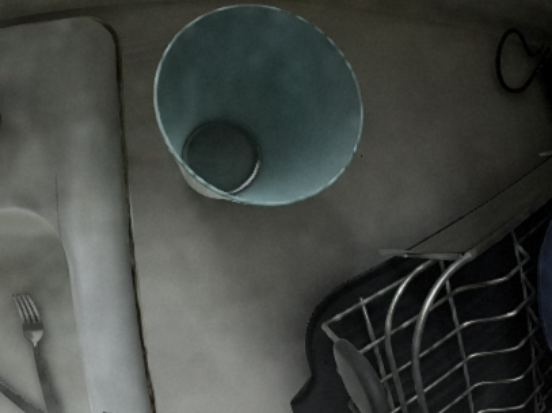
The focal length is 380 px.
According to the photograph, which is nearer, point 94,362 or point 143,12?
point 94,362

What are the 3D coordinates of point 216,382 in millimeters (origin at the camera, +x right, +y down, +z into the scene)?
(-40, 129, 258)

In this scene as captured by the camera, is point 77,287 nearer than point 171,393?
Yes

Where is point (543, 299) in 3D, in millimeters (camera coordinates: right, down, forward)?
(211, 71, 245)

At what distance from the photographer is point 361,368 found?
15.4 cm

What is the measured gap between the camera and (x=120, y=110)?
25.0cm

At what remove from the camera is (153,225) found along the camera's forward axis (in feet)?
0.833

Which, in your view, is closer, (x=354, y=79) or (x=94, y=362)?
(x=354, y=79)

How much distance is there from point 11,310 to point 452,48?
1.905 feet

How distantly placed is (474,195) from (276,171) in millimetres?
221

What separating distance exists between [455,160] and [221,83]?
9.35 inches

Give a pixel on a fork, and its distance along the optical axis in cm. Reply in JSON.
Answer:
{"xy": [33, 412], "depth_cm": 36.0}

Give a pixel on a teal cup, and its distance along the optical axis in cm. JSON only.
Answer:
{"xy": [266, 141], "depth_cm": 25.7}

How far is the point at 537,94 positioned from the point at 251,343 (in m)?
0.441

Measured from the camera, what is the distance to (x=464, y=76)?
0.353 meters

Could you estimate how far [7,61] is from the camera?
0.718ft

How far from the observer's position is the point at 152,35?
263mm

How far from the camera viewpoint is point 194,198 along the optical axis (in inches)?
10.38

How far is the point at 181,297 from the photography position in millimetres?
256
